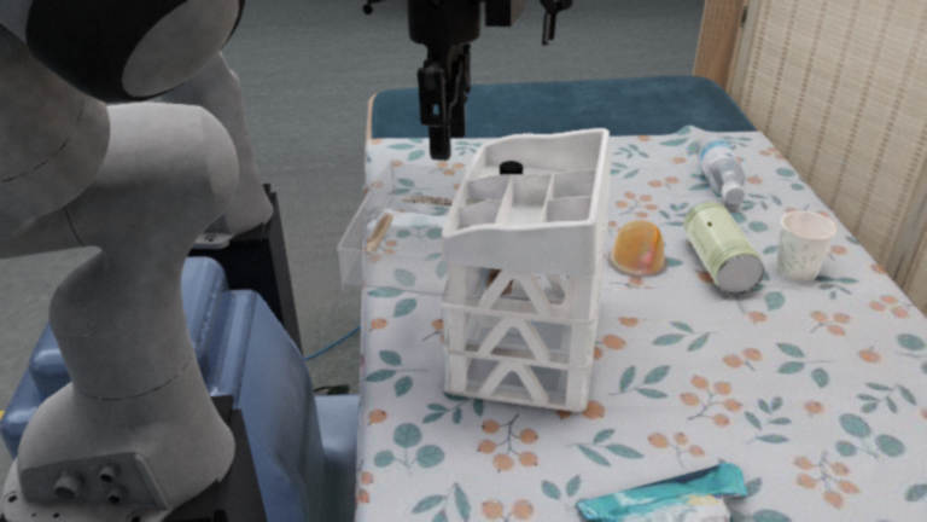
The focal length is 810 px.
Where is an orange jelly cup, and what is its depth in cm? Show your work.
Position in the image: (634, 237)
Endpoints: (615, 237), (668, 263)
Apparent size = sqrt((668 - 615)**2 + (263 - 237)**2) = 59 px
Physical size ~ 8.5 cm
Distance from the camera = focal length * physical size / apparent size = 810 * 8.5 / 59 = 116.7 cm
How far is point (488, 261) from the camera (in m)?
0.802
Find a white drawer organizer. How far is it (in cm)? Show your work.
Position in the image: (499, 352)
Endpoints: (338, 244), (602, 271)
Apparent size = sqrt((602 - 338)**2 + (271 - 244)**2) = 265 px
Physical size ~ 28.6 cm
Distance from the camera = focal length * physical size / apparent size = 810 * 28.6 / 265 = 87.4 cm
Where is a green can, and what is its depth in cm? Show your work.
Position in the image: (706, 220)
Endpoints: (702, 261), (743, 234)
Apparent size = sqrt((743 - 702)**2 + (261 - 234)**2) = 49 px
Physical size ~ 6.4 cm
Distance from the camera = focal length * physical size / apparent size = 810 * 6.4 / 49 = 105.8 cm
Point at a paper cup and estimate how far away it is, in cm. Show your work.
Position in the image: (803, 262)
Endpoints: (801, 281), (810, 212)
Apparent size = sqrt((810 - 801)**2 + (281 - 212)**2) = 70 px
Physical size ~ 9.5 cm
Distance from the camera = focal length * physical size / apparent size = 810 * 9.5 / 70 = 109.9 cm
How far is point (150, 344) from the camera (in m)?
0.706
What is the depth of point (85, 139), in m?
0.496
